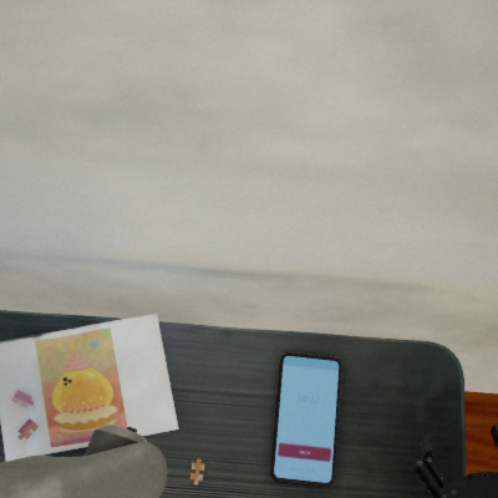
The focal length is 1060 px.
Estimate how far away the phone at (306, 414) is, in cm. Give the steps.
Physical size ≈ 16.4 cm
Endpoints: (301, 485), (312, 354)
Apparent size = √((312 − 301)² + (485 − 354)²) = 131 px
Distance from the camera = focal length × physical size ÷ apparent size = 1060 × 16.4 ÷ 131 = 132.7 cm
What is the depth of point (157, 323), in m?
1.358
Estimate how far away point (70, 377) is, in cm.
133.0
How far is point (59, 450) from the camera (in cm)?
129.8
